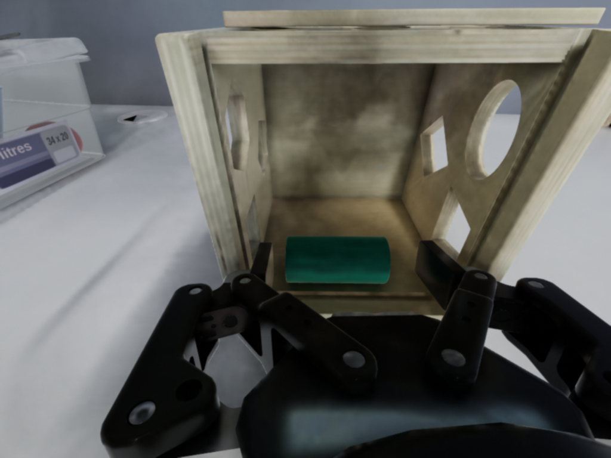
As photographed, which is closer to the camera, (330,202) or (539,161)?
(539,161)

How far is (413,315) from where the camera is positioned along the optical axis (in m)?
0.095

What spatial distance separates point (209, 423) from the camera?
65mm

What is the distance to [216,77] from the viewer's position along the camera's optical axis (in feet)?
0.329

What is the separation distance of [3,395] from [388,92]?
283mm

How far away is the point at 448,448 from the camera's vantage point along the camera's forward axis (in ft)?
0.113

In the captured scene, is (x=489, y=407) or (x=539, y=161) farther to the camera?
(x=539, y=161)

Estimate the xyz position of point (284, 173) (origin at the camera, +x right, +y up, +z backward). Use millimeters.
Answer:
(-19, 49, -240)

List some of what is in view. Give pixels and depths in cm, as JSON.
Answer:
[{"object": "shape sorter sliding lid", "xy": [497, 14], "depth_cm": 9.0}, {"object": "green cylinder block", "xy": [322, 263], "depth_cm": 15.5}, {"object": "white plastic lid", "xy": [36, 50], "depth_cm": 26.1}]

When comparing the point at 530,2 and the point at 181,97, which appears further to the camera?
the point at 530,2

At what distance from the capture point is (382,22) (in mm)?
92

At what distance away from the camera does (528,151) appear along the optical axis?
111 millimetres

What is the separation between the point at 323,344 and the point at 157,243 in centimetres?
19.4

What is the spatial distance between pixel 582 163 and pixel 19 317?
55.8 centimetres

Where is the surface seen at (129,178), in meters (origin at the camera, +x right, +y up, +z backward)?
(-0.202, 0.058, -0.311)

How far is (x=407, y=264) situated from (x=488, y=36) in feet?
0.429

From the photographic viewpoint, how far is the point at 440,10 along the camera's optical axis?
90mm

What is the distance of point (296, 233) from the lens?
8.40 inches
